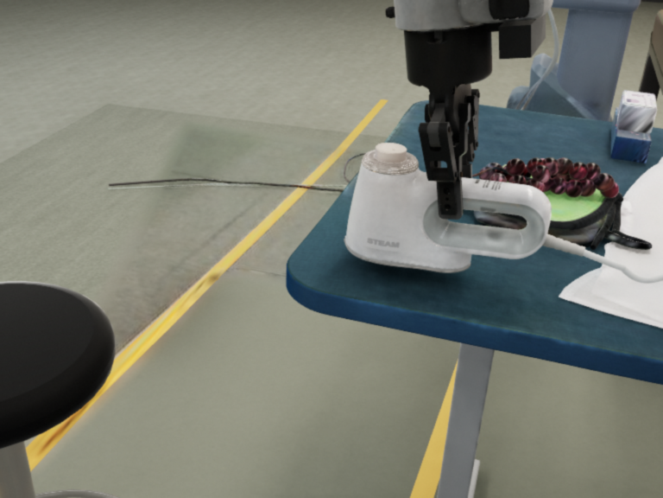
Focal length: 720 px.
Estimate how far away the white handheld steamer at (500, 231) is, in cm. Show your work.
Physical size ≈ 22.2 cm
Endpoints: (353, 195), (583, 252)
Size in the image = √((583 − 353)² + (252 − 195)²) = 237 px
Distance = focal length × physical size / size in the image = 720 × 22.2 / 237 = 67.4 cm
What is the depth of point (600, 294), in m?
0.714
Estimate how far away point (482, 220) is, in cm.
84.1
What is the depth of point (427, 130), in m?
0.605
